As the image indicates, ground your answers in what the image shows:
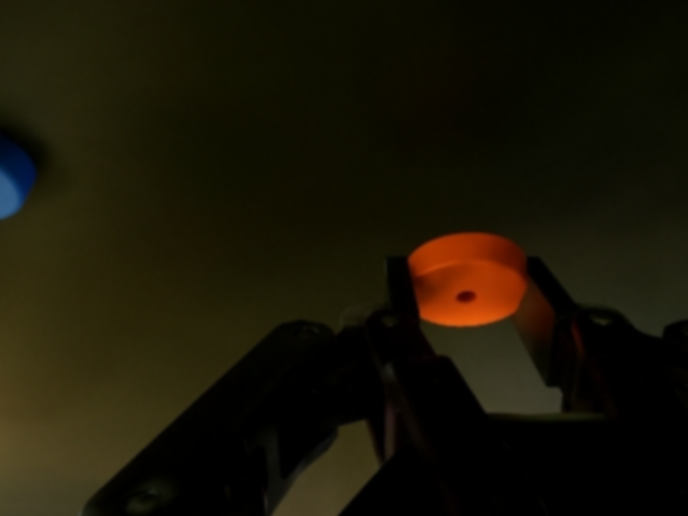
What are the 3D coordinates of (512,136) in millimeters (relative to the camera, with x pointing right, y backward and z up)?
(50, -163, 36)

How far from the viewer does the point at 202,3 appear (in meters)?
0.13

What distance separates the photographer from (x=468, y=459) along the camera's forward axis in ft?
0.26

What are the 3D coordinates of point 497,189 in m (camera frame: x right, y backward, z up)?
(0.051, -0.186, 0.023)

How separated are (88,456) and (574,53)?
0.53 metres

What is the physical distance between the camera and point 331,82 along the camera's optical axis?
147 millimetres

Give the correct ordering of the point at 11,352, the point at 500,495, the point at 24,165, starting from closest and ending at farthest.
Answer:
1. the point at 500,495
2. the point at 24,165
3. the point at 11,352

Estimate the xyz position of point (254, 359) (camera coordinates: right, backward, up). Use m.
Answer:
(-0.017, -0.113, -0.020)

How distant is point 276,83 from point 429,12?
4.4 cm

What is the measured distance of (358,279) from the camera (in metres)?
0.24

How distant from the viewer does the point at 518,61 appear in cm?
13.9

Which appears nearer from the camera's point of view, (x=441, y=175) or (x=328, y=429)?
(x=328, y=429)

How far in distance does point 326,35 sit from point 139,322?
0.624 ft

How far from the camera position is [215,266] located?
0.23 meters

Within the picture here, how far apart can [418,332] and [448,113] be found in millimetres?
68

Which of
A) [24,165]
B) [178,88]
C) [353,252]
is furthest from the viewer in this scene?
[353,252]

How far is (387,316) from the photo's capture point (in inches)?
4.98

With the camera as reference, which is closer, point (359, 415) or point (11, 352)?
point (359, 415)

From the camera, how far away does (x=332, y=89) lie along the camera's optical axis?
0.489 feet

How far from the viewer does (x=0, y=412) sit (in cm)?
40.5

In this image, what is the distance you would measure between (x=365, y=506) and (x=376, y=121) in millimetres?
107

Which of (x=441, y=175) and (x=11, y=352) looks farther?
(x=11, y=352)

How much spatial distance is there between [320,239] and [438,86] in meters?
0.08
